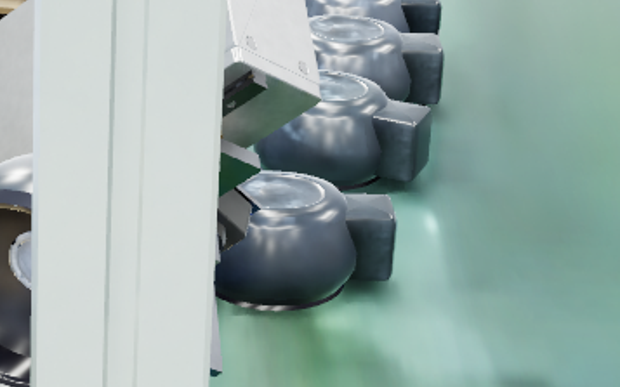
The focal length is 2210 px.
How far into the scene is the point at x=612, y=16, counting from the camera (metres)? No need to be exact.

1.5 metres

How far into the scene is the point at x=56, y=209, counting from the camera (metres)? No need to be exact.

0.5 metres

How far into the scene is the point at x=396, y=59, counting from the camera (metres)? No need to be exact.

1.3 metres

